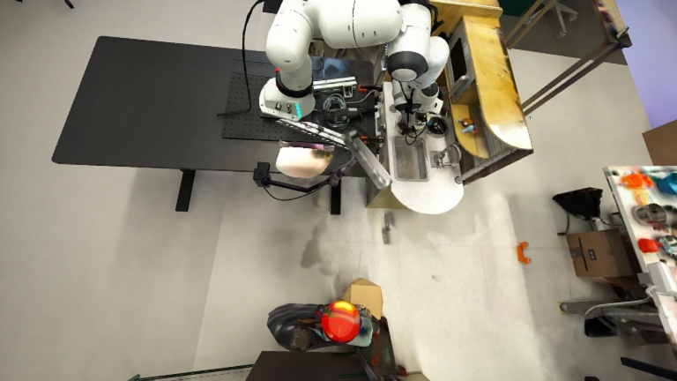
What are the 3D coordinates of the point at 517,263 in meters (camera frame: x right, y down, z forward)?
(1.291, 0.526, 1.785)

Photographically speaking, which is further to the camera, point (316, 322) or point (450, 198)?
point (450, 198)

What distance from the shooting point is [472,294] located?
1.683m

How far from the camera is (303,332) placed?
3.067ft

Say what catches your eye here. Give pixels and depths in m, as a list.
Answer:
- microwave (463, 69): 1.054 m
- sink (412, 163): 1.358 m

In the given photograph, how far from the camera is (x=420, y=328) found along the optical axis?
1.582 meters

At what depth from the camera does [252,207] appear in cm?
168.5

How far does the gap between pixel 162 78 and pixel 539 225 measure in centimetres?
255.7

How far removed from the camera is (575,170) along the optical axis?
6.837 feet

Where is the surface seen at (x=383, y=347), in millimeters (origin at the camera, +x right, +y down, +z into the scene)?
(269, 944, 1490)

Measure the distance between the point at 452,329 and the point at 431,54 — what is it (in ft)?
5.393

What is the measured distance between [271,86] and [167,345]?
153.6 centimetres

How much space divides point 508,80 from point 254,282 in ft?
5.463

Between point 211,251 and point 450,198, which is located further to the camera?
point 211,251

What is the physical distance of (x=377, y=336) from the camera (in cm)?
150.8

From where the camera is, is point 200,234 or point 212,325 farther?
point 200,234

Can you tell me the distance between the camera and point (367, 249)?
1691 millimetres

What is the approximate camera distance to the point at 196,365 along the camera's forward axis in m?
1.391
